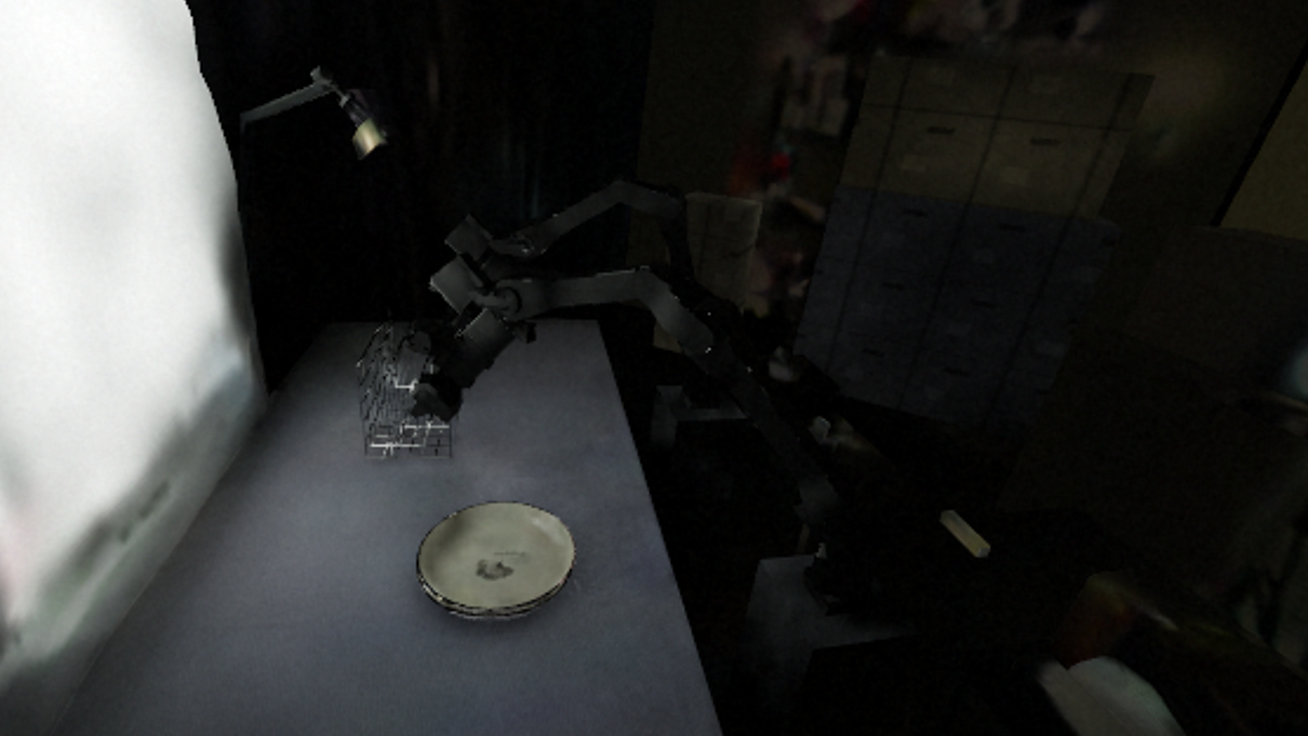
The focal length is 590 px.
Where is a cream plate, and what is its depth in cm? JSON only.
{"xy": [459, 556], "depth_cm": 70.3}
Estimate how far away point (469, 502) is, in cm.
81.9
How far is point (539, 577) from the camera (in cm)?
68.3
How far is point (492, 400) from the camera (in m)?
1.082
